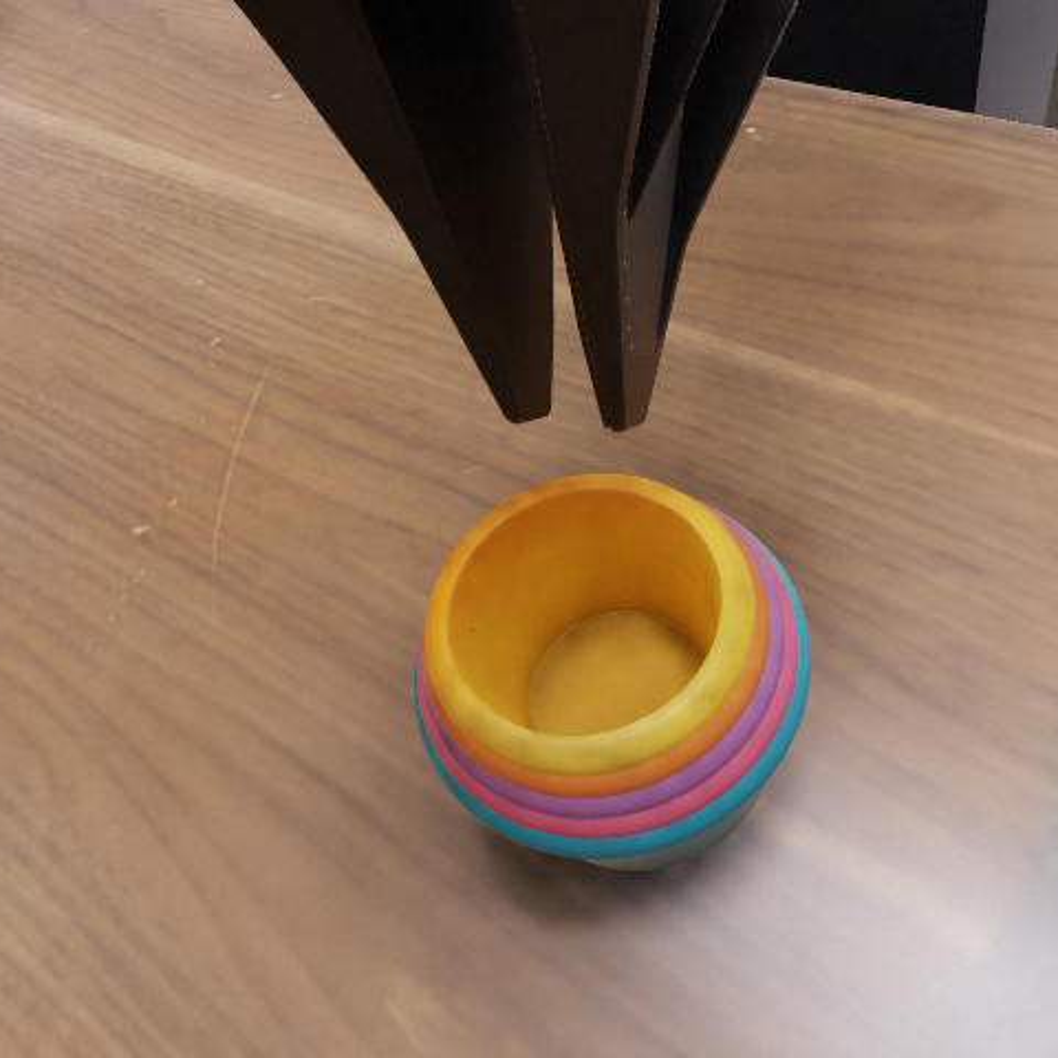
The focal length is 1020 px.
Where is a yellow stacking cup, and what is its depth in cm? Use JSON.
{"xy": [653, 644], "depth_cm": 20.8}
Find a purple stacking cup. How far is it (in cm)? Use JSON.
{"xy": [563, 810], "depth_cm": 16.5}
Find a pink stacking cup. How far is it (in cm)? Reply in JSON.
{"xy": [724, 779], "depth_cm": 16.5}
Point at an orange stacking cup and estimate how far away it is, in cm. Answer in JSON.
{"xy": [682, 752], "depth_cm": 16.0}
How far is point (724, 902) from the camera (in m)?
0.20
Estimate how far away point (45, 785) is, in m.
0.26
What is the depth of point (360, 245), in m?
0.34
